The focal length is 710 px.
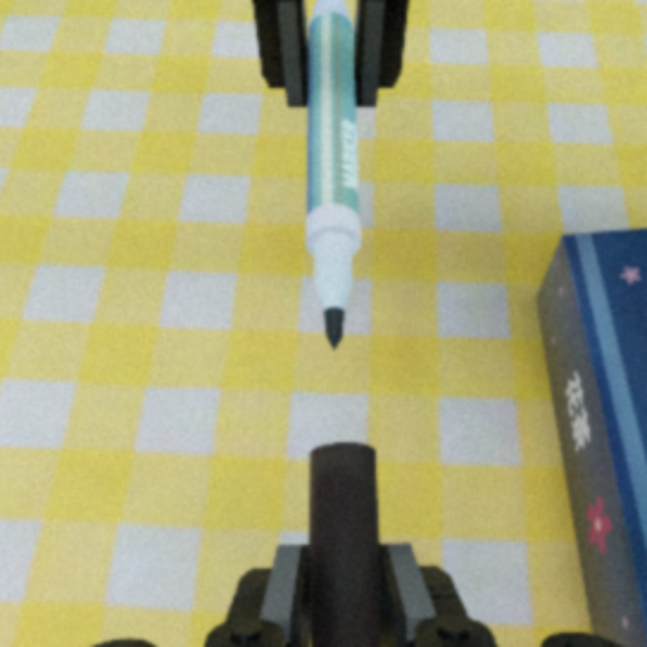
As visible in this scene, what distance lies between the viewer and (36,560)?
0.777 feet

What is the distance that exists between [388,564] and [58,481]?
0.522 ft

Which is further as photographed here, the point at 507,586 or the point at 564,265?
the point at 564,265

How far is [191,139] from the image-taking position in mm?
346

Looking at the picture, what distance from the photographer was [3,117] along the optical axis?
35.6cm

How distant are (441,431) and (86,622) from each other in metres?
0.137

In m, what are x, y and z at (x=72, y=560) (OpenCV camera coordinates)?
(-0.084, 0.081, 0.237)

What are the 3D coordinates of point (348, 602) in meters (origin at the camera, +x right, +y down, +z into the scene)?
(0.005, 0.056, 0.136)

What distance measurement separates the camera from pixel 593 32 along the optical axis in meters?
0.386

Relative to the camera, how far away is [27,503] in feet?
0.814

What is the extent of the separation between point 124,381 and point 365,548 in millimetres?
158

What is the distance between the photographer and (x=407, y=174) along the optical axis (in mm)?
332

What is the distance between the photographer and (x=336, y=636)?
0.133 meters

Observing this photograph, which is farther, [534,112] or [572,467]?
[534,112]

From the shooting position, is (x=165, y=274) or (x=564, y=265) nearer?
(x=564, y=265)

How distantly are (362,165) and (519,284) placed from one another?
93 millimetres

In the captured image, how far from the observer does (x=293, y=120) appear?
35.3cm

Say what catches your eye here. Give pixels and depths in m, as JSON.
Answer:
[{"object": "marker", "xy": [329, 193], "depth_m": 0.199}]
